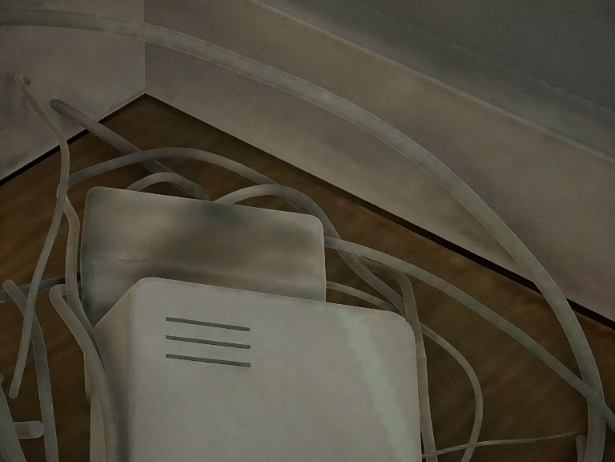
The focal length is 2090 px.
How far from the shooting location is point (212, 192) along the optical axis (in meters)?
0.610

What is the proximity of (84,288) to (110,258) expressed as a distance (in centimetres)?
1.1

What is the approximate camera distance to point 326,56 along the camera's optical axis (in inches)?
23.16

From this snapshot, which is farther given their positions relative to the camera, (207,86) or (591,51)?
(207,86)

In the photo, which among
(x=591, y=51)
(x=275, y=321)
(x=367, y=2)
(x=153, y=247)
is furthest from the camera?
(x=367, y=2)

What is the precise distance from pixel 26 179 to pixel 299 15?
9.5 centimetres

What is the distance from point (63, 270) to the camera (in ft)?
1.898

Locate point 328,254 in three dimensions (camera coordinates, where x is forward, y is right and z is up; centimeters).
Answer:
(58.9, 0.6, -0.7)

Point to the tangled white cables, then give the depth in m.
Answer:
[576, 338], 0.531 m

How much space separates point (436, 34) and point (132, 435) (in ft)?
0.613

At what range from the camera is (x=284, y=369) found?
1.529ft

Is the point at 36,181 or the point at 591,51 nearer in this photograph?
the point at 591,51

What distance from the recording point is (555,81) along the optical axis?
1.855 feet

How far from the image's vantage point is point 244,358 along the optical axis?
46.3cm

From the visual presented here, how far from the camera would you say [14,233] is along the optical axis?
59.1cm

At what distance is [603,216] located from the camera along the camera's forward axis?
0.551 metres

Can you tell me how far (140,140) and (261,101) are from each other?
0.041 metres

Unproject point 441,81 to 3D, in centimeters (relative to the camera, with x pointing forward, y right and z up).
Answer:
(56.6, 3.6, 4.0)
